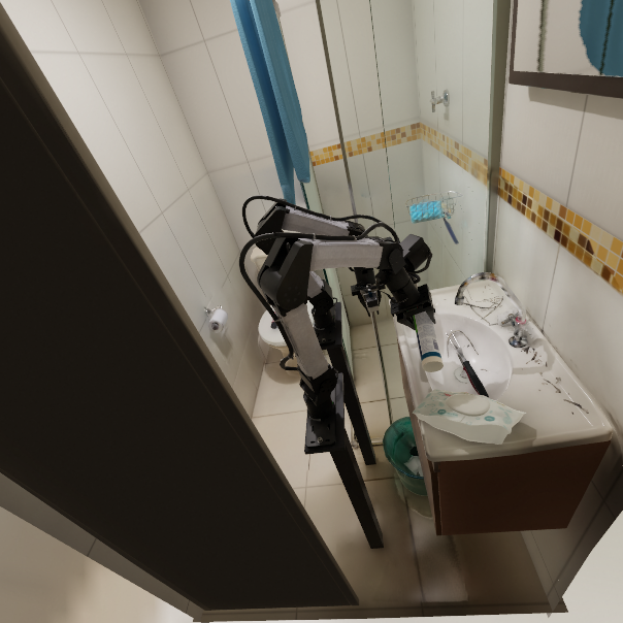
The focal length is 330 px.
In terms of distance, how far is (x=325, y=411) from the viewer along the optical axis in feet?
2.652

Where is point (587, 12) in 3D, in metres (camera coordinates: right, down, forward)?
(0.384, -0.414, 0.443)

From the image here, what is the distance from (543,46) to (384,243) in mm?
423

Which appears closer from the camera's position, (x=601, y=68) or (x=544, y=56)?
(x=601, y=68)

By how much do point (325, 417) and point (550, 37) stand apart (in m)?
0.844

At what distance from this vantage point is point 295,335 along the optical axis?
67.6 cm

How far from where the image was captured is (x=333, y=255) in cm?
64.1

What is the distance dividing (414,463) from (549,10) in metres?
1.495

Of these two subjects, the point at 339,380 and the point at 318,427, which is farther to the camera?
the point at 339,380

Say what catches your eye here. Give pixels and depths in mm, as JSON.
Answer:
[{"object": "chrome tap spout", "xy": [474, 277], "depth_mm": 750}]

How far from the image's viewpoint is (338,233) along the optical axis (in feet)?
2.950

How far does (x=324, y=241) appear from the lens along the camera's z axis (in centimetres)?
63.5

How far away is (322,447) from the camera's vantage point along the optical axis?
77.0cm

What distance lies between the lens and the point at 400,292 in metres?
0.782

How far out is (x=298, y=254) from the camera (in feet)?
1.897

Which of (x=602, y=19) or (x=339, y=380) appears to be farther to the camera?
(x=339, y=380)

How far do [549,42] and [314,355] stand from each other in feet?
2.278

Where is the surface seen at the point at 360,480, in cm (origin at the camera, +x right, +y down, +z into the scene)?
(15.6, 52.9, 104.9)
